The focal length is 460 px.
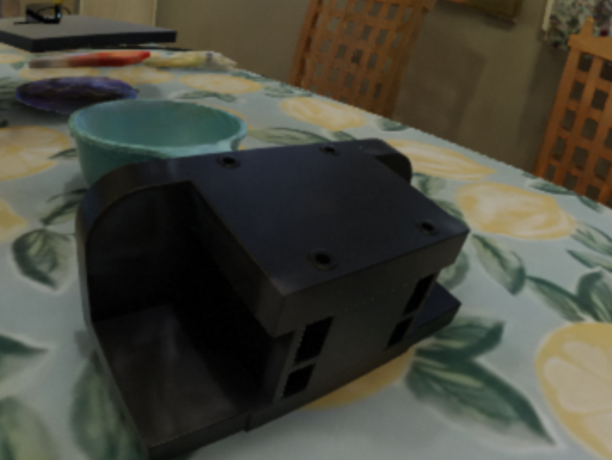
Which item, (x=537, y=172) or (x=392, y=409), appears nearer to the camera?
(x=392, y=409)

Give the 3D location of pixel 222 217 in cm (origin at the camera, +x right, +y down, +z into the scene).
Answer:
(-1.5, -0.2, 8.4)

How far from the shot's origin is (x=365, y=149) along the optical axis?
0.414ft

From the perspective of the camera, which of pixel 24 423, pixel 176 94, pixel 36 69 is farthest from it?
pixel 36 69

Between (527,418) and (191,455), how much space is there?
0.277 feet

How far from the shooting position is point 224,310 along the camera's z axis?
0.10 metres

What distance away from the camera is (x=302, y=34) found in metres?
1.21

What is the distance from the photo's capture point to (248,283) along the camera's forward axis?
8.0 cm

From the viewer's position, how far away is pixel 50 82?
0.941 ft

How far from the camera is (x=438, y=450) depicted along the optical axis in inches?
3.83

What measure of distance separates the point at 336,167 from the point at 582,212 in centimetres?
21.4

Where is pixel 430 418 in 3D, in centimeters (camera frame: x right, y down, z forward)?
(3.0, 4.7, 10.6)

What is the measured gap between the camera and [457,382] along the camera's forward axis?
0.12m

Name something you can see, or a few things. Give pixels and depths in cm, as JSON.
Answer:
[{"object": "black rectangular slab", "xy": [98, 38], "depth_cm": 50.5}]

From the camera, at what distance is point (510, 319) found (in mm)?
147

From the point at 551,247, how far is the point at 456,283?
2.89 inches

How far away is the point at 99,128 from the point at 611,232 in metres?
0.27

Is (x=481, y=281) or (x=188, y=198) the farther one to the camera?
(x=481, y=281)
